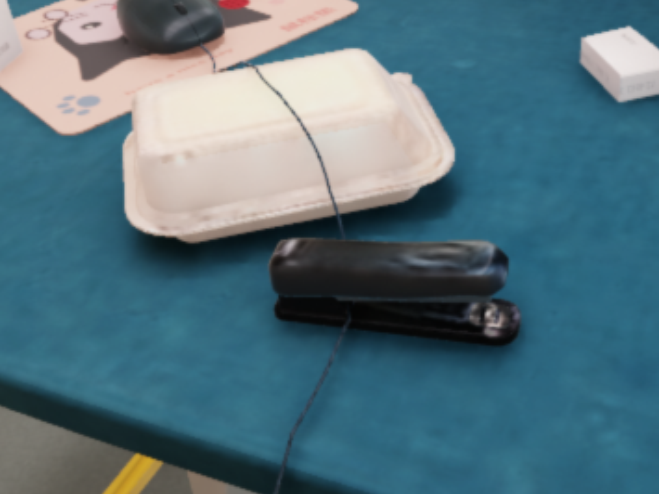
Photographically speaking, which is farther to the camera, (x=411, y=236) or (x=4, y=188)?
(x=4, y=188)

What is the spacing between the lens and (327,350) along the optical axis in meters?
0.487

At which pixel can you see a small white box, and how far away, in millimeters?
(641,77), 630 millimeters

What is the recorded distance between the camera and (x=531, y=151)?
605 mm

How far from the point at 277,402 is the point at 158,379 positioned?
6.1 centimetres

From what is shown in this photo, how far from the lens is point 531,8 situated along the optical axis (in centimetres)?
76.1

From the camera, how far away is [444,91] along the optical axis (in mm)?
672

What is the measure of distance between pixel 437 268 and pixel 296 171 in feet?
0.388

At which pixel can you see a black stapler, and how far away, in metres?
(457,283), 0.449 metres

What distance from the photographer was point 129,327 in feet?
1.685

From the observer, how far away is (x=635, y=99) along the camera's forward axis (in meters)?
0.642

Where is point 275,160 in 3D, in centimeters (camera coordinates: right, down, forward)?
(-2.8, -4.6, 53.2)

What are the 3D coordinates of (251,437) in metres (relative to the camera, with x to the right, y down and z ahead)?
(-0.034, 0.083, 0.449)

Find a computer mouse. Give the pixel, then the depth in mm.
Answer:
[160, 6], 744 mm

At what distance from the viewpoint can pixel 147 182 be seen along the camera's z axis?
53.1 cm

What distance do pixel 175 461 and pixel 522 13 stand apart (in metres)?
0.453

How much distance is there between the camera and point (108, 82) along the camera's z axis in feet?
2.364

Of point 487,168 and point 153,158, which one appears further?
point 487,168

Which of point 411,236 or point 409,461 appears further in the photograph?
point 411,236

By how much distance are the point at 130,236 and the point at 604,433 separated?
285 mm
